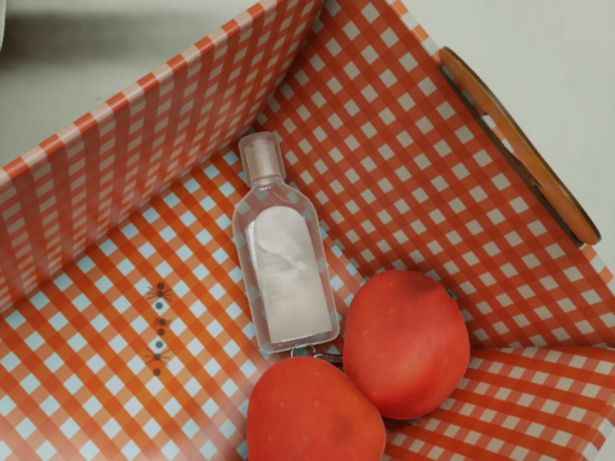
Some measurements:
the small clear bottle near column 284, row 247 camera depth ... 28.0 cm
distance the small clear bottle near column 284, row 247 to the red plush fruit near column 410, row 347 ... 6.4 cm
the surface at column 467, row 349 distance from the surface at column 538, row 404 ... 3.3 cm
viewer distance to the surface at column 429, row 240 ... 28.1 cm
